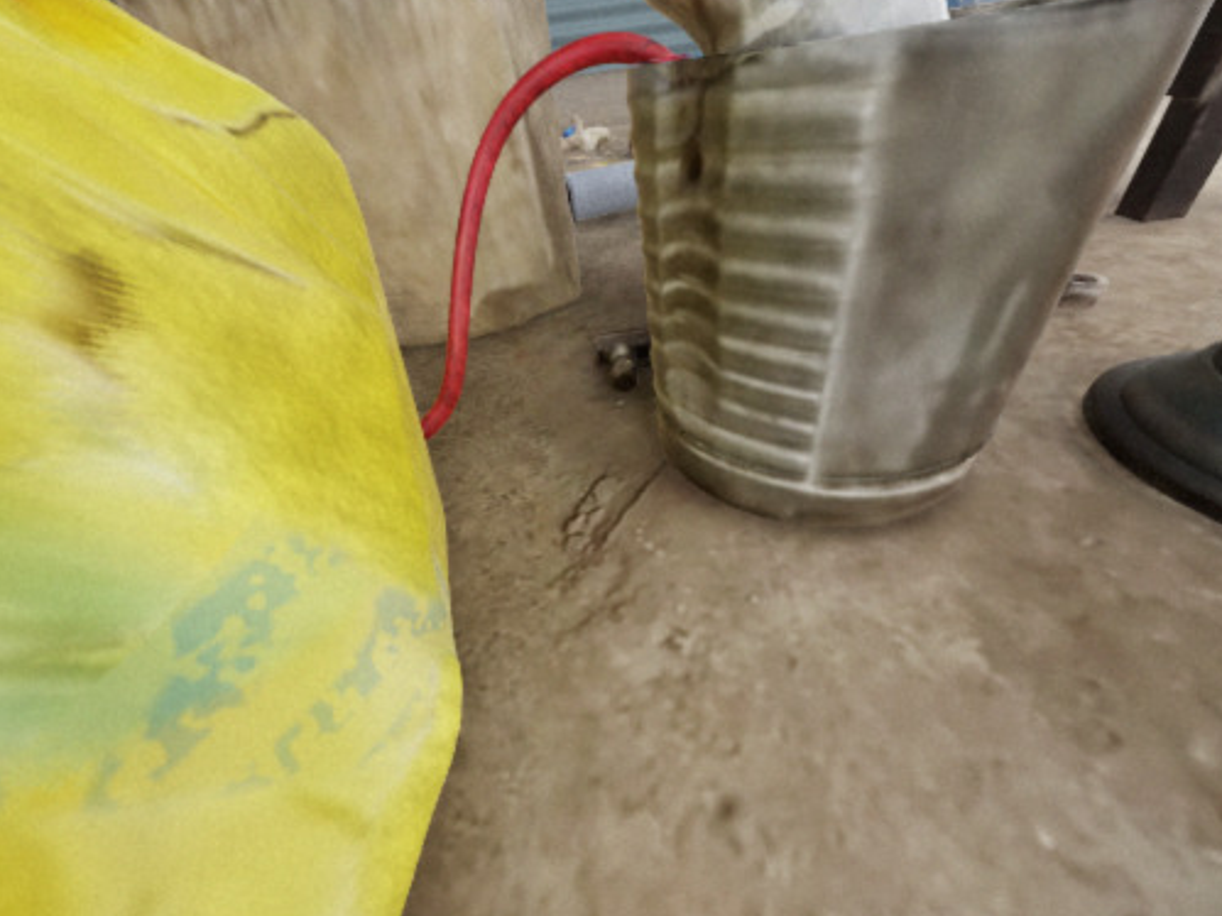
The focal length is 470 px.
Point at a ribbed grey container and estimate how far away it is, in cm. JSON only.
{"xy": [809, 199], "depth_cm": 15.1}
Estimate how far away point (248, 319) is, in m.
0.117
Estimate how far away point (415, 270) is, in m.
0.358
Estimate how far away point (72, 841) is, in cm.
7.5
